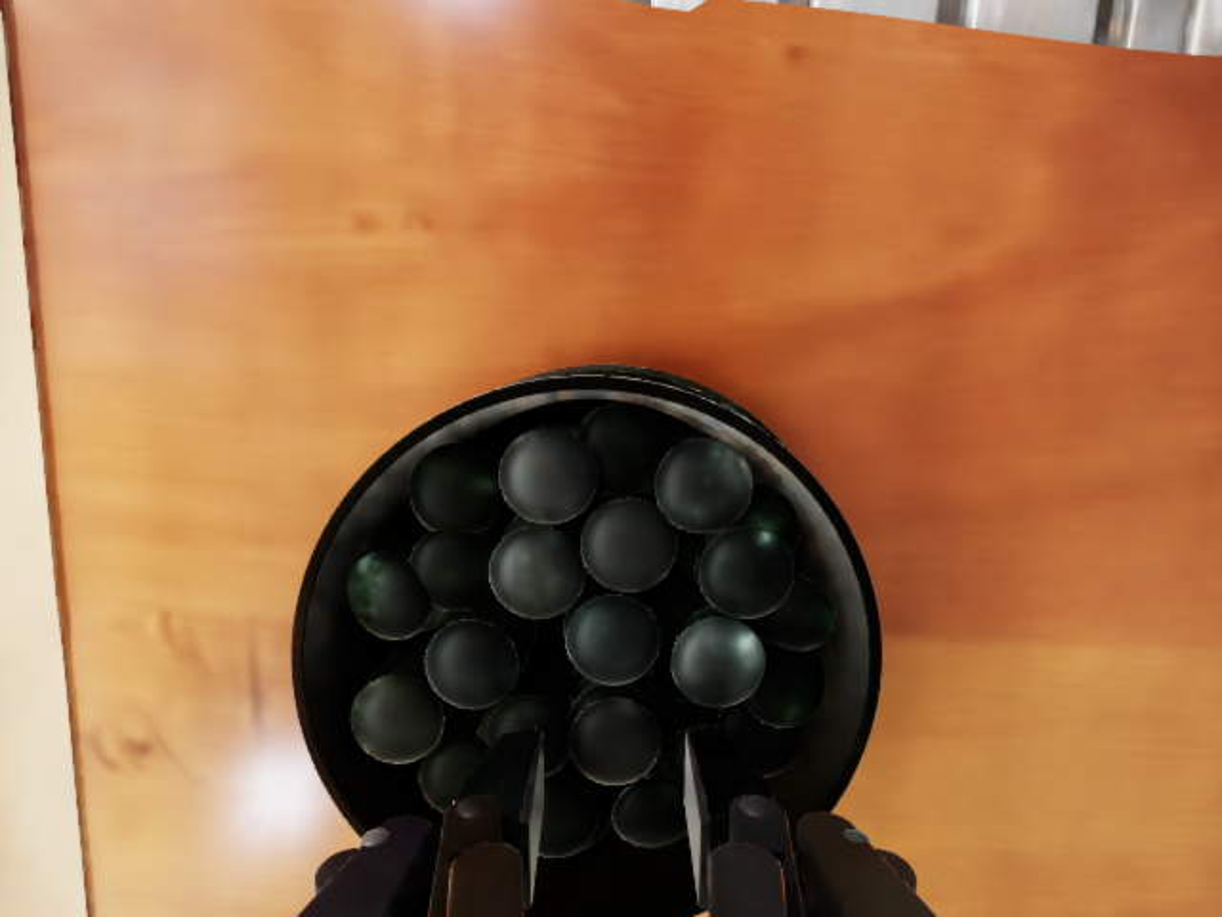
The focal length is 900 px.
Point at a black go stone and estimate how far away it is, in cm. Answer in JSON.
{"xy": [615, 556], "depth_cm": 19.2}
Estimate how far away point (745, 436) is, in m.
0.183
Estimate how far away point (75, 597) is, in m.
0.251
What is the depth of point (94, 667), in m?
0.255
